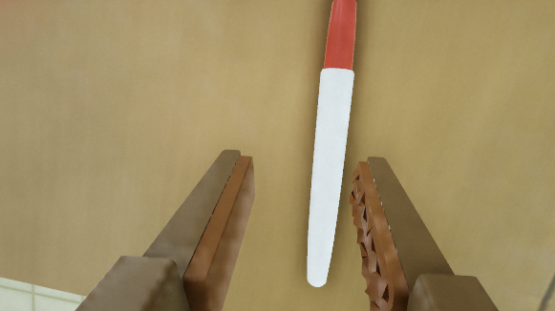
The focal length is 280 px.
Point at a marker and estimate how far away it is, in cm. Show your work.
Position in the image: (330, 117)
Edges: (315, 140), (345, 144)
Apparent size = √((345 - 315)² + (144 - 140)²) = 30 px
True size ≈ 1.1 cm
Distance = focal length × true size / apparent size = 280 × 1.1 / 30 = 10.3 cm
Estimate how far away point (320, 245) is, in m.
0.111
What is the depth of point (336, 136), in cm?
10.1
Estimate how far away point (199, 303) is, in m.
0.039
